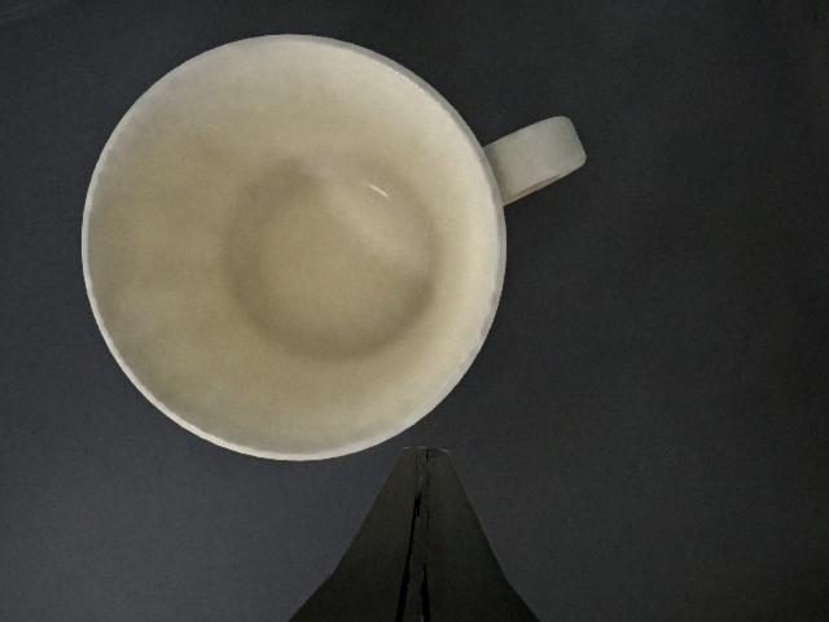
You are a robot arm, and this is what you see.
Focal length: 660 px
**Question:** gripper aperture needed for the cream cup, in millimeters?
**Answer:** 89 mm

**Question:** What depth does the camera see the cream cup at, in millimeters?
**Answer:** 193 mm

